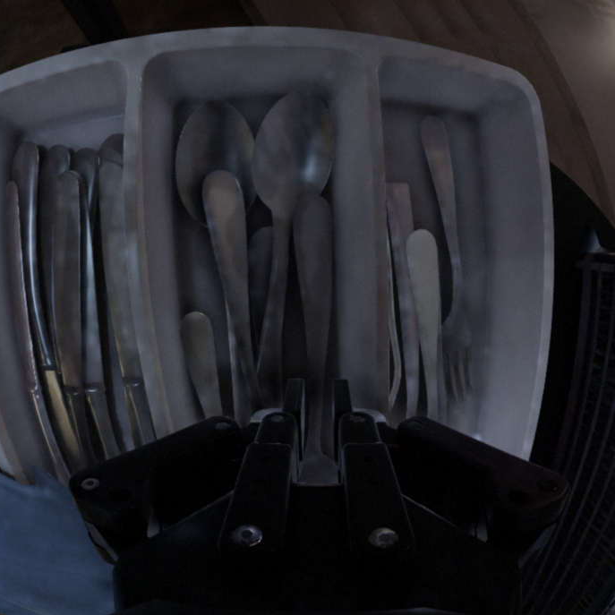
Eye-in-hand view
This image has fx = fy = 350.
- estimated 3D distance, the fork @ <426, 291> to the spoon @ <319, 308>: 5.9 centimeters
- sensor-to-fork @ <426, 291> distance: 17.2 centimeters
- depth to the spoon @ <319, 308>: 15.7 centimeters
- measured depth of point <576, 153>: 101.4 centimeters
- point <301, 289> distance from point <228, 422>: 6.8 centimeters
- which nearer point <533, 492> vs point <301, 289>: point <533, 492>
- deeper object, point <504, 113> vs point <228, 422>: point <504, 113>
